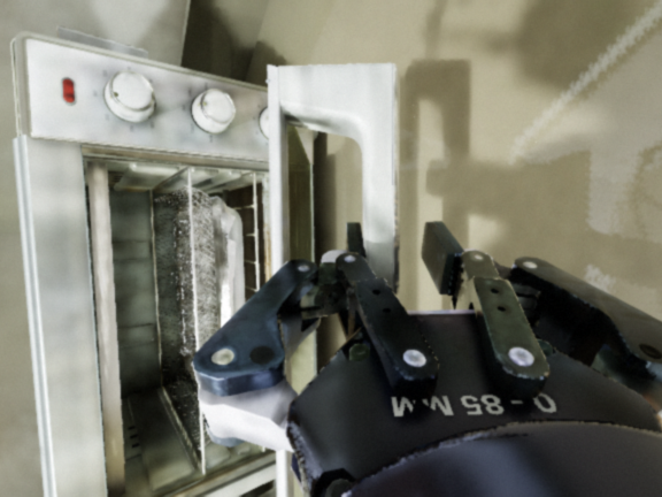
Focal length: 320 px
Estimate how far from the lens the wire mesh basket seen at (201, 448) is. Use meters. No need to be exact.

Around 0.33 m

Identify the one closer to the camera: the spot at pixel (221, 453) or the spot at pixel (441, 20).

The spot at pixel (441, 20)

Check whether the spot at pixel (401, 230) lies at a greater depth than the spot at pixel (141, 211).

No

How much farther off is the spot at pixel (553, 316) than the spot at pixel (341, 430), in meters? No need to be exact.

Around 0.04 m

